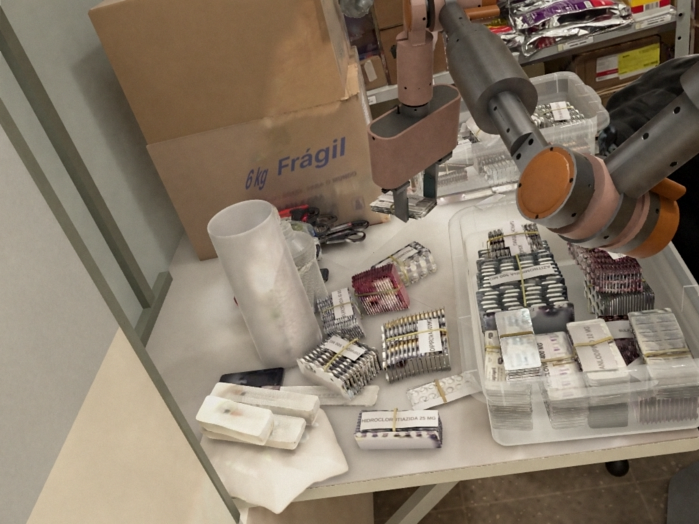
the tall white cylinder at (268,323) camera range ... 33.8in
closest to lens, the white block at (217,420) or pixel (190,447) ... pixel (190,447)
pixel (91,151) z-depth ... 40.6in
